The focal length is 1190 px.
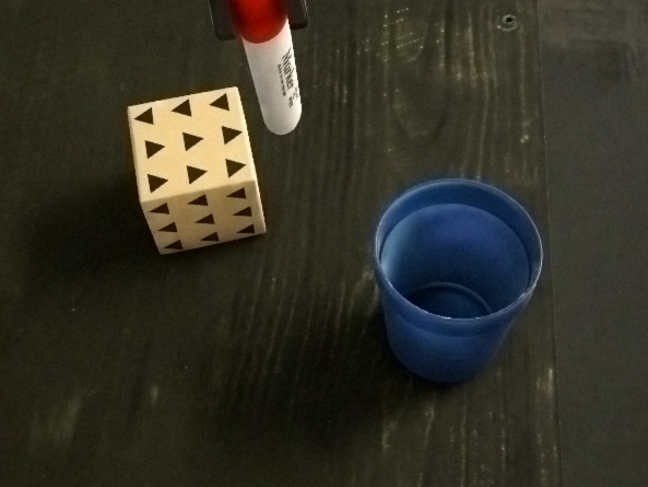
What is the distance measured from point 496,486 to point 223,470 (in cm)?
12.8

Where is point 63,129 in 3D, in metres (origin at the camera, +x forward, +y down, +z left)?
(0.665, -0.063, 0.145)

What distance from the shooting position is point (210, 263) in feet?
2.033

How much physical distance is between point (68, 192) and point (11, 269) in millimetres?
54

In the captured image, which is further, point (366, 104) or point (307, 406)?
point (366, 104)

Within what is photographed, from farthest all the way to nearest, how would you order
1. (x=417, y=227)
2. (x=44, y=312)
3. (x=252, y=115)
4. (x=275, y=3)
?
(x=252, y=115), (x=44, y=312), (x=417, y=227), (x=275, y=3)

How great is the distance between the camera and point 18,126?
66.6 cm

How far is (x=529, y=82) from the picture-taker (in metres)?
0.680

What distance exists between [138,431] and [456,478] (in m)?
0.152

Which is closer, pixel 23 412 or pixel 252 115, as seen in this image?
pixel 23 412

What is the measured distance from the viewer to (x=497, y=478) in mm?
558

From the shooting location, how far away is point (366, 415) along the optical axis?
57.5 centimetres

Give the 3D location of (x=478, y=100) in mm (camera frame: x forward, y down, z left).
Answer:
(674, -81, -88)

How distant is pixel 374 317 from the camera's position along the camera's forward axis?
60.2 centimetres

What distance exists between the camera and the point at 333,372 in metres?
0.587

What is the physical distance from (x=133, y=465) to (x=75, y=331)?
0.259ft

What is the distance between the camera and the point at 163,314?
604 millimetres
